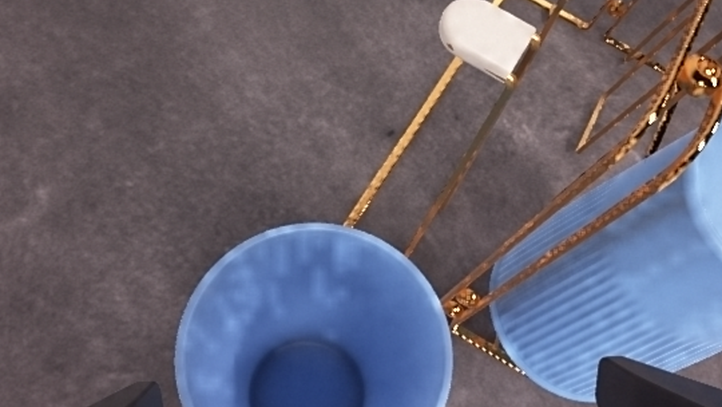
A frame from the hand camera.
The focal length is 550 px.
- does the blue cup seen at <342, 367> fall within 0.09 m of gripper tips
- nope
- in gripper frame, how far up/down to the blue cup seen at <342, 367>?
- down by 0.070 m
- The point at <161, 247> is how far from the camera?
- about 0.282 m
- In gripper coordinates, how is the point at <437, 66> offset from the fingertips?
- right by 0.055 m, then up by 0.073 m, then forward by 0.266 m
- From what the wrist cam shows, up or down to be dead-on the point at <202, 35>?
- up
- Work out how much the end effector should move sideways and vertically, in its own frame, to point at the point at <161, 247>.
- left by 0.098 m, then down by 0.017 m
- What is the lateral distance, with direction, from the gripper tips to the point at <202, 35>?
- left by 0.087 m
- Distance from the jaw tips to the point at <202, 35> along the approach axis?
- about 0.263 m
